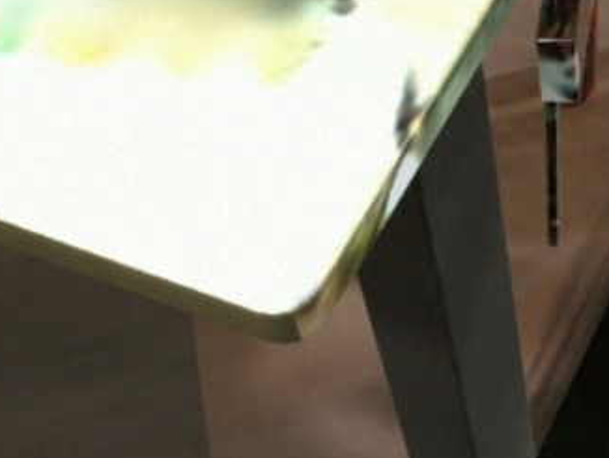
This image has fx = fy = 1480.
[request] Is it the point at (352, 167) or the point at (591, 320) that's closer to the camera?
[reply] The point at (352, 167) and the point at (591, 320) differ in depth, and the closer of them is the point at (352, 167).
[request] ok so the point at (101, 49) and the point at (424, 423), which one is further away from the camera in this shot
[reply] Depth comparison of the point at (101, 49) and the point at (424, 423): the farther is the point at (424, 423).
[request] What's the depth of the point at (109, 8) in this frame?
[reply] The point at (109, 8) has a depth from the camera of 20.2 inches.
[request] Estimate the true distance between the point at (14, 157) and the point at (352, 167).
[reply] The distance from the point at (14, 157) to the point at (352, 167) is 4.4 inches.
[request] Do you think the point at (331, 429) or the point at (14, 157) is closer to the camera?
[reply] When the point at (331, 429) and the point at (14, 157) are compared by distance to the camera, the closer is the point at (14, 157).
